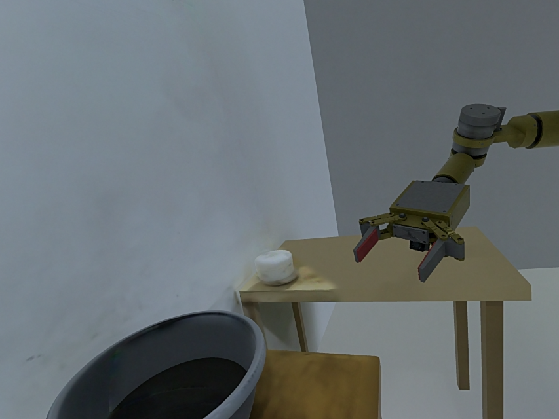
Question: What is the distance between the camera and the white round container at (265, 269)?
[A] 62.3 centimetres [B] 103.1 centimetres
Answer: B

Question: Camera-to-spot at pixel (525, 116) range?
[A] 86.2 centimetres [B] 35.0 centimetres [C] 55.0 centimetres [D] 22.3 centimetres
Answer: C

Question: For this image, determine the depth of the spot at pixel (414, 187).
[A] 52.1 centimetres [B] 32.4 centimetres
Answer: A

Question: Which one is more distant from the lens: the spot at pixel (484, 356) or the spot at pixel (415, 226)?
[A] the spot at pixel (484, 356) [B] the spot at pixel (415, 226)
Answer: A

